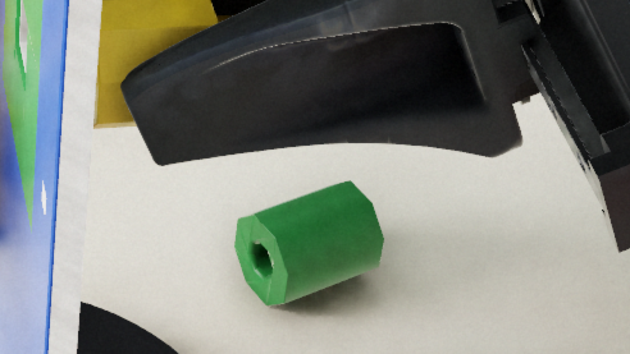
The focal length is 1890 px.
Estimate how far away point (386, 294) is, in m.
0.54
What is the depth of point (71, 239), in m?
0.27
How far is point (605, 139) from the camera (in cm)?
32.0
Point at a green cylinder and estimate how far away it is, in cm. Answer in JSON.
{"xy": [279, 272], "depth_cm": 51.9}
